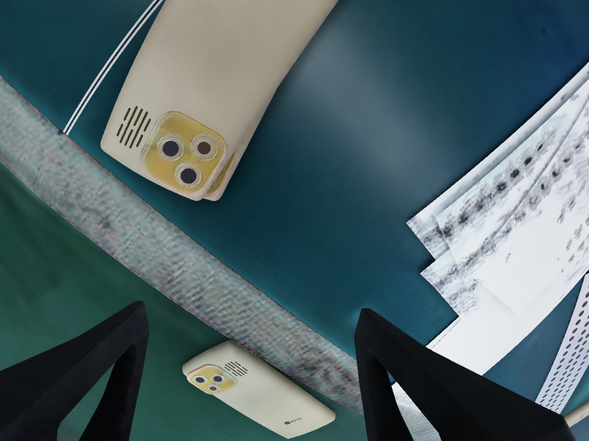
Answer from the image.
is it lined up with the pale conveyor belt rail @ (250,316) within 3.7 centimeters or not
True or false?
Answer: False.
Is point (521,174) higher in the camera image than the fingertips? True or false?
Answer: True.
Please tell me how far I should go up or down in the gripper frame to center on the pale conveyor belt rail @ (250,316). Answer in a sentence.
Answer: Move the gripper 7 centimeters down.
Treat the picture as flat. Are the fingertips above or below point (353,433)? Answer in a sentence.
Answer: The fingertips appear above point (353,433) in the picture.
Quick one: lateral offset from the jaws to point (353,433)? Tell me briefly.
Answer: Roughly 9 centimeters to the right for point (353,433).
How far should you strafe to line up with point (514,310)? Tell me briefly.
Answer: Close to 19 centimeters to the right.
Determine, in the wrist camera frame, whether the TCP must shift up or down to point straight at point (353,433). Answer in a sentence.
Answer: Move the hand down.
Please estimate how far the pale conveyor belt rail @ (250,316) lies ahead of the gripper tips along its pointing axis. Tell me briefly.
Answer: About 7 centimeters.
